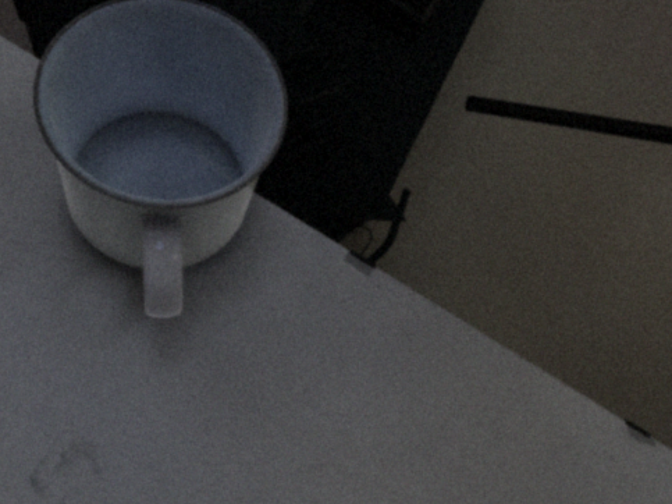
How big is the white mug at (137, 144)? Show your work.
True span ~ 12.9 cm
Edges: (79, 229), (227, 13)
Apparent span = sqrt((227 - 79)**2 + (229 - 13)**2) = 262 px
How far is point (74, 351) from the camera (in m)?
0.340
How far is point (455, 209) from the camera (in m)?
1.052
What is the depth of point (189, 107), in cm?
38.2
